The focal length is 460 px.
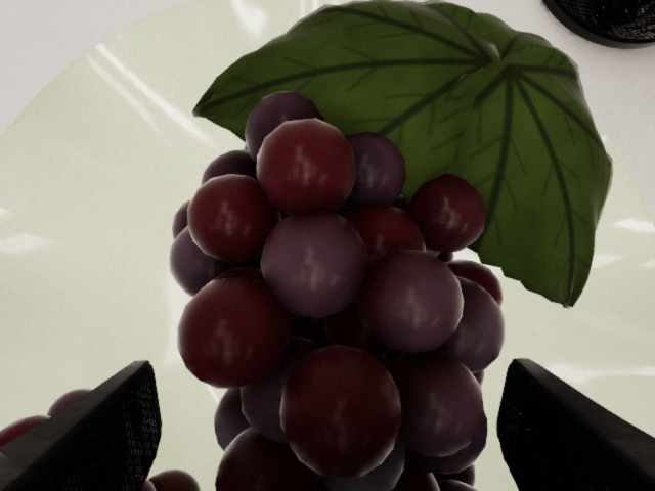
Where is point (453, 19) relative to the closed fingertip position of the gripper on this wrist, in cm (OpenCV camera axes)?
(3.1, -9.3, 0.1)

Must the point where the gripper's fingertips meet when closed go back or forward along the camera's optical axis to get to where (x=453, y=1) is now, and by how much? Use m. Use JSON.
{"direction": "forward", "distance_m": 0.070}

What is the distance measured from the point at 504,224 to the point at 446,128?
1.03 inches

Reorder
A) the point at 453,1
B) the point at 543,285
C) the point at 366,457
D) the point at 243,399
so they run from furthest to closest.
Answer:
the point at 453,1 > the point at 543,285 > the point at 243,399 > the point at 366,457

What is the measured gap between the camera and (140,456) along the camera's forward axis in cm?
10.3

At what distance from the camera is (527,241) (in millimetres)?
110

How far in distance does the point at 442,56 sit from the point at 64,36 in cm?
15.5

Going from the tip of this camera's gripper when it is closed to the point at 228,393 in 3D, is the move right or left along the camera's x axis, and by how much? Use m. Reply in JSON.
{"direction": "left", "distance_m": 0.025}

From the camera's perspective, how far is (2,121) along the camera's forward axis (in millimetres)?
179

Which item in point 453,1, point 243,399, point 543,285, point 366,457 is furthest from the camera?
point 453,1

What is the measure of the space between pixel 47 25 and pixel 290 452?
18.8cm

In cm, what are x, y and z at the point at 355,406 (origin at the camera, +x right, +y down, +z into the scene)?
(0.4, 2.4, 6.8)

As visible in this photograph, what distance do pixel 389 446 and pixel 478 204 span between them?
0.057 metres

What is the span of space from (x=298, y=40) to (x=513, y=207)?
65mm

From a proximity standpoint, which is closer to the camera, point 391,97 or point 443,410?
point 443,410

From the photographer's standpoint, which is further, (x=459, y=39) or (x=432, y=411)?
(x=459, y=39)

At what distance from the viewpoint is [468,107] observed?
0.104 metres

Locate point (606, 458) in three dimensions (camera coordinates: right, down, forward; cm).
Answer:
(4.5, 3.4, 7.3)

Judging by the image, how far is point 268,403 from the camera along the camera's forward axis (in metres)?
0.084

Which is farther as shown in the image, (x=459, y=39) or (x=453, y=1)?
(x=453, y=1)

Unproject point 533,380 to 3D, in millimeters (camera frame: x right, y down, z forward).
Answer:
(45, 29, 98)

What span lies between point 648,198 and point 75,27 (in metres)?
0.240

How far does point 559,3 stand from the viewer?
0.585 ft

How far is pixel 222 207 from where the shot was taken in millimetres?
90

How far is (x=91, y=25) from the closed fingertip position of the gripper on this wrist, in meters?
0.170

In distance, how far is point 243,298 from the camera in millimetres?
77

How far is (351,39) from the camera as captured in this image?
108 millimetres
